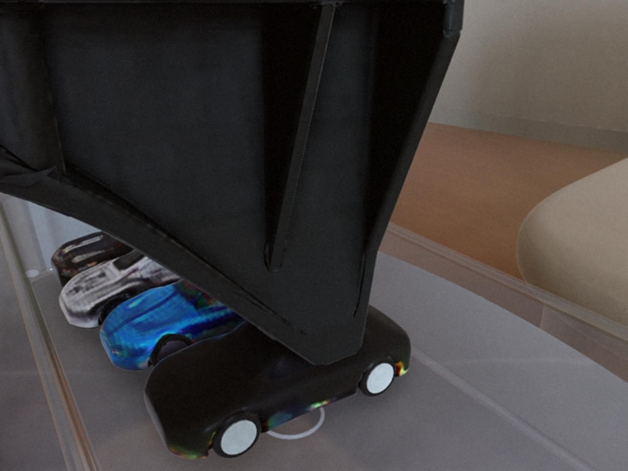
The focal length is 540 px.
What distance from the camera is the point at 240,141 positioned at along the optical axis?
86mm

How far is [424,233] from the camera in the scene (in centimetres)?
130.2

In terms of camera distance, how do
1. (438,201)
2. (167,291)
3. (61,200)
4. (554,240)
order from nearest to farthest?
1. (61,200)
2. (167,291)
3. (554,240)
4. (438,201)

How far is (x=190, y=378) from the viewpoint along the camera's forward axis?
0.127 m

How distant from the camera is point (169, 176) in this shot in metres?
0.082

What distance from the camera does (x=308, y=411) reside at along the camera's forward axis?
0.130 m

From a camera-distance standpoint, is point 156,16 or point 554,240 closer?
point 156,16

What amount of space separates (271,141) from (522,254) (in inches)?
20.86

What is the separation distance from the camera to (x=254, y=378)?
124mm

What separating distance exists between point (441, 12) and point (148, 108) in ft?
0.148

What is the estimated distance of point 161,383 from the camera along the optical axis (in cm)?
12.9

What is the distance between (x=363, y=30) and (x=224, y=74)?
2.7 cm

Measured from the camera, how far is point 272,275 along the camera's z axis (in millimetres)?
100

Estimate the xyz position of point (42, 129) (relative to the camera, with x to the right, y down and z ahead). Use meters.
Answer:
(-0.031, -0.012, 0.060)

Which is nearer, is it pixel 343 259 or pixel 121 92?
pixel 121 92

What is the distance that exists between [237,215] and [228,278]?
0.038ft

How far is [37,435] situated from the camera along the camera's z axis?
0.431 ft

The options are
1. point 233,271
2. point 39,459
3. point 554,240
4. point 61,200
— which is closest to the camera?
point 61,200

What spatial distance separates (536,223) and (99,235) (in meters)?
0.498

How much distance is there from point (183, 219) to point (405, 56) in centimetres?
4.5

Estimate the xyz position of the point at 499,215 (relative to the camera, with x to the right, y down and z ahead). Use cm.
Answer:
(49.1, -5.3, 141.8)

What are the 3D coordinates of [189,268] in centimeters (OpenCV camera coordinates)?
(-1.9, 0.5, 8.4)
